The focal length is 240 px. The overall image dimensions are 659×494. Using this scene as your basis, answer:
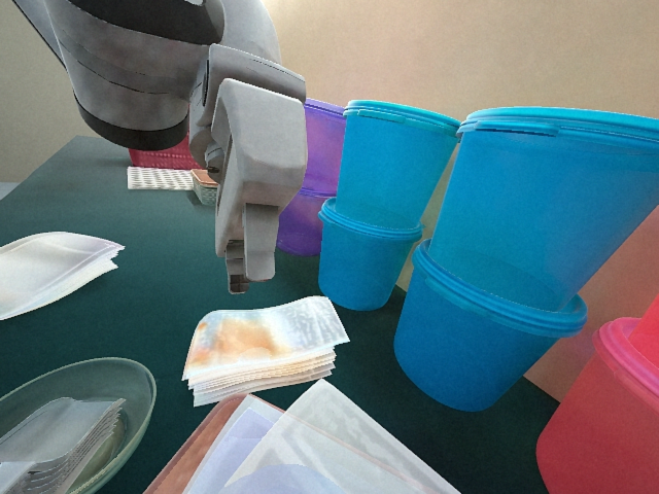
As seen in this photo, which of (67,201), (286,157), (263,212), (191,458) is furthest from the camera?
(67,201)

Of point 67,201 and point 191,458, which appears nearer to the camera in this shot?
point 191,458

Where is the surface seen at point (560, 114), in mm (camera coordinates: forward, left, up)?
(202, -193, 110)

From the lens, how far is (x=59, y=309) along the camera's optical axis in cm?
37.6

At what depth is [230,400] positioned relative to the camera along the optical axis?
215mm

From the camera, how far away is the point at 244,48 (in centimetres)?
21.0

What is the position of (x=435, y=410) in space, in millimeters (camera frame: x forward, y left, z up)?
(339, -148, -229)

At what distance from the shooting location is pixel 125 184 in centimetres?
95.7

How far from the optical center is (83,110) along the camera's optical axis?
23.5cm

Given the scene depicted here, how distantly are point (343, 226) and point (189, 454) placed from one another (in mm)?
336

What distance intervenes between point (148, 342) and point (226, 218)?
297mm

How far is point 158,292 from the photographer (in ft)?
1.470

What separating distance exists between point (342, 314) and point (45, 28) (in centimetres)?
52.3

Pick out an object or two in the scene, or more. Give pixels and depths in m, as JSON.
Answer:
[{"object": "pouch", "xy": [31, 274], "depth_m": 0.385}, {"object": "stained white sheet", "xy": [218, 333], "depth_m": 0.327}, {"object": "white scoop", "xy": [36, 442], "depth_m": 0.195}, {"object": "pink lid", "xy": [613, 330], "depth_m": 0.246}, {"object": "blue tub", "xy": [381, 192], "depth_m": 0.395}]

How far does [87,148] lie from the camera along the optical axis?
4.597 ft

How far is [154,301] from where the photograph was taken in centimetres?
42.8

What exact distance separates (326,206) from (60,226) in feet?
2.179

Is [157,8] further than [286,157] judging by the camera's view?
Yes
